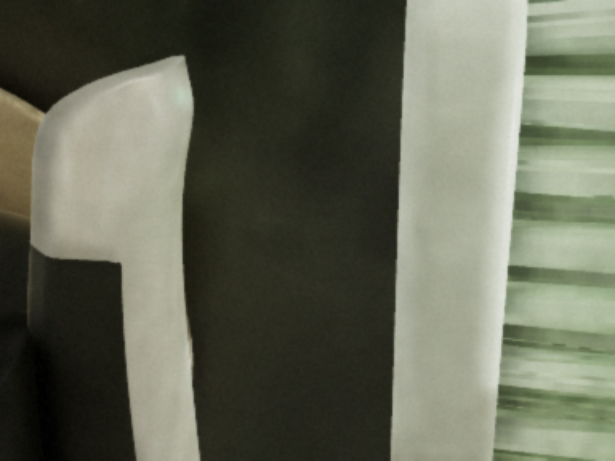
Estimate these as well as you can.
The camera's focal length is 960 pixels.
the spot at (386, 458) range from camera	303 mm
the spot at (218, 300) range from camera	283 mm
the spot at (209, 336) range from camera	287 mm
